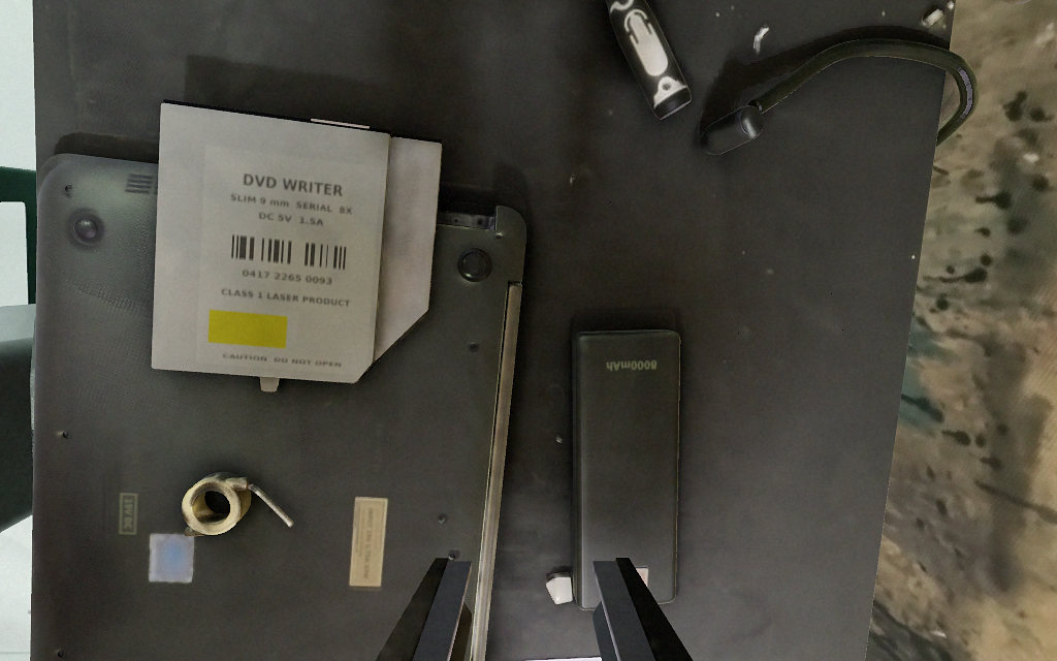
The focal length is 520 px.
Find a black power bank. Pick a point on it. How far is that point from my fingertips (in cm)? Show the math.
Where the fingertips would meet: pixel (532, 589), depth ~ 16.5 cm
Black power bank: pixel (632, 394), depth ~ 29.6 cm
Ahead = object depth - fingertip depth = 29.6 - 16.5 = 13.1 cm
Right of the fingertips ~ 5.8 cm
Down from the fingertips ~ -4.6 cm
Distance = sqrt(ahead**2 + right**2 + down**2) = sqrt(13.1**2 + 5.8**2 + (-4.6)**2) = 15.0 cm
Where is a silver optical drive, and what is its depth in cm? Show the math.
Location: (326, 226)
Edges: (156, 240), (433, 264)
Span in the image = sqrt((433 - 156)**2 + (264 - 240)**2) = 278 px
Actual span ~ 12.9 cm
Depth = focal length * actual span / span in the image = 520 * 12.9 / 278 = 24.1 cm
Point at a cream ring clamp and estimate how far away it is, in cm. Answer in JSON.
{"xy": [241, 499], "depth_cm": 25.6}
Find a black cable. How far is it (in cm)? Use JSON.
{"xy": [733, 131], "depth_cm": 26.8}
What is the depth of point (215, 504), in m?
0.27
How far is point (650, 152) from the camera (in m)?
0.30
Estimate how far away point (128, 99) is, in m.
0.27
